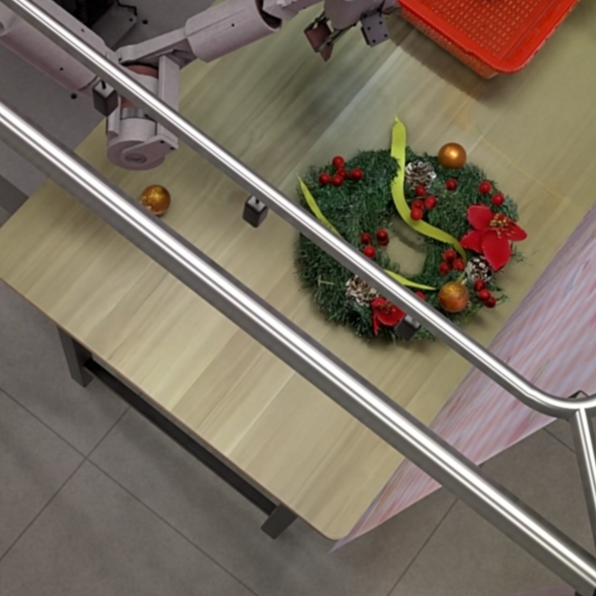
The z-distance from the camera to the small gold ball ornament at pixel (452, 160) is 1.57 m.
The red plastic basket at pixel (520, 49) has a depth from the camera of 1.64 m.
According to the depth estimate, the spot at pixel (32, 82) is 2.00 m from the camera.
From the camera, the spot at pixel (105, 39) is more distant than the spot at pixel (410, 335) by 1.33 m.
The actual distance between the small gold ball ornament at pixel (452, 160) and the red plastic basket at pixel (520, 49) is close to 0.20 m.
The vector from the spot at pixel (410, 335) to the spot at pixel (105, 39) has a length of 1.46 m.
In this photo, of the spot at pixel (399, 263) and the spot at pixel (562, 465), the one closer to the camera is the spot at pixel (399, 263).
